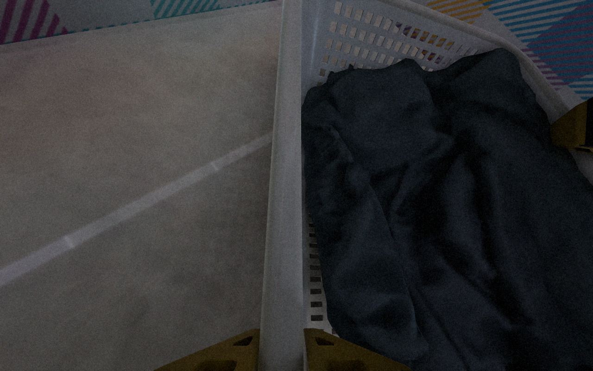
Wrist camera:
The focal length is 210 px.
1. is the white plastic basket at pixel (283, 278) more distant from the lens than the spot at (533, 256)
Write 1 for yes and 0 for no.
0
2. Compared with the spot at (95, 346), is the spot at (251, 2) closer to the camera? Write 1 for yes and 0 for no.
0
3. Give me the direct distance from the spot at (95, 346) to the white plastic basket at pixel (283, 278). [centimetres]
16.1 cm
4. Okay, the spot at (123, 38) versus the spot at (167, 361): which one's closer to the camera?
the spot at (167, 361)
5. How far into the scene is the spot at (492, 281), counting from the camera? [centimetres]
16.1 cm
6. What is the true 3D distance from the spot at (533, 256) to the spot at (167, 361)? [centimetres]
26.8 cm
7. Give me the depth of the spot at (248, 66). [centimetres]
25.1 cm
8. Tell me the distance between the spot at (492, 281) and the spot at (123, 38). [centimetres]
40.8 cm
